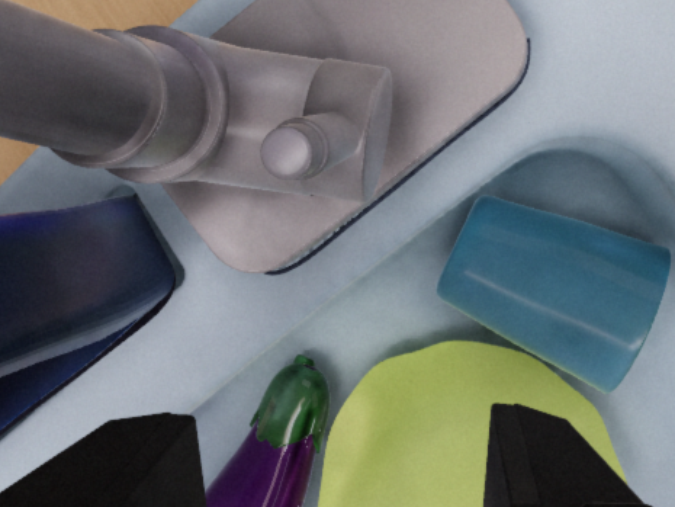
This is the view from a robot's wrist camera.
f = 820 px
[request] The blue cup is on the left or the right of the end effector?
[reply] Hmm, right.
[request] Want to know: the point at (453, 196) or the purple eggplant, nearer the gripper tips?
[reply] That's the point at (453, 196).
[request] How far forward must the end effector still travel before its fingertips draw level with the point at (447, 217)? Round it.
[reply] Around 4 inches to go.
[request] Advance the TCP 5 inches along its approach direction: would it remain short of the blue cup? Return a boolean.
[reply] False
